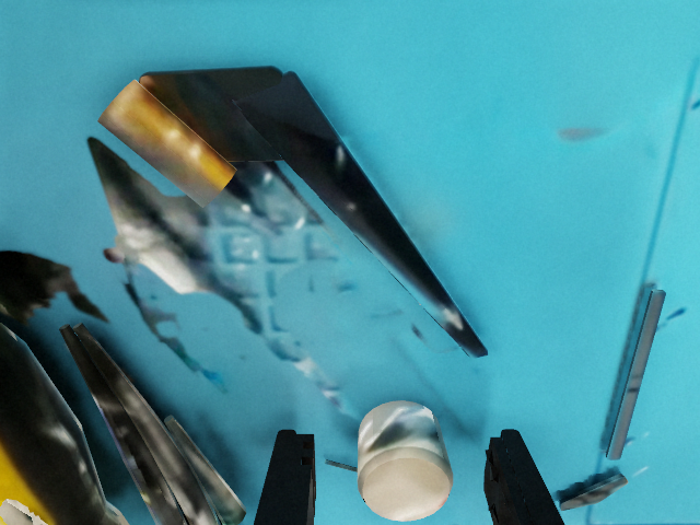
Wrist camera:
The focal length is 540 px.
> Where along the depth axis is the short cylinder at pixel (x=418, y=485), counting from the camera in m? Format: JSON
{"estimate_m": 0.105}
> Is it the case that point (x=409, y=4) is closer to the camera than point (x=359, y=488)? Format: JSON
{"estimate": true}
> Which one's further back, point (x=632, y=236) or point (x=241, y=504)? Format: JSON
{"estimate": "point (x=241, y=504)"}
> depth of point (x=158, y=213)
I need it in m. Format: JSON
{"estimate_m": 0.099}
